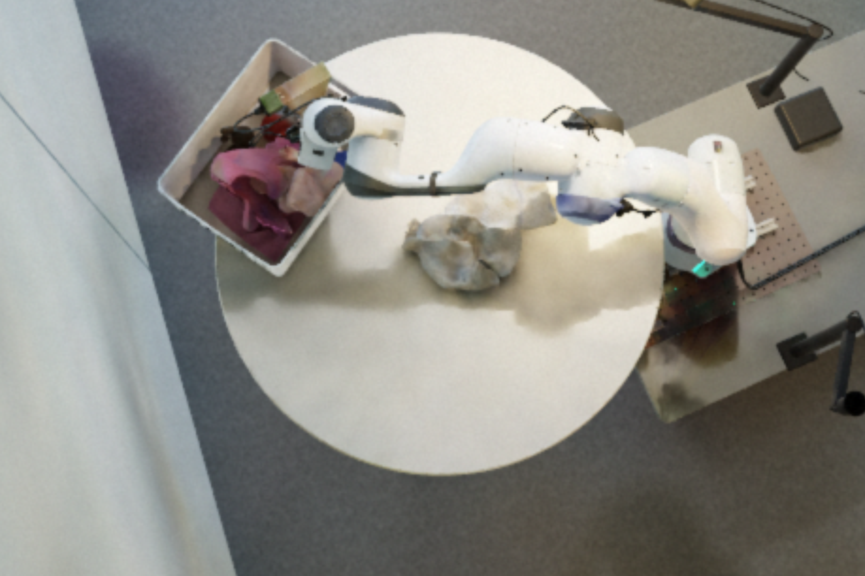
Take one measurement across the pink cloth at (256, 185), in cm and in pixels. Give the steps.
Real span ≈ 20.3 cm
Edge pixels: (256, 148), (256, 248)
Span in pixels = 248 − 148 = 100 px
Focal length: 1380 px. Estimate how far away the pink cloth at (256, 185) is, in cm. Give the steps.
Distance = focal length × real span / span in pixels = 1380 × 20.3 / 100 = 280.1 cm
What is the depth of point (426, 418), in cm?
271.6
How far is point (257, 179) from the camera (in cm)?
271.8
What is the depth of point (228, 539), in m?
3.670
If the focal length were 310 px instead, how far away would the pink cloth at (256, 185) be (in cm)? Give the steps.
Distance = focal length × real span / span in pixels = 310 × 20.3 / 100 = 62.9 cm
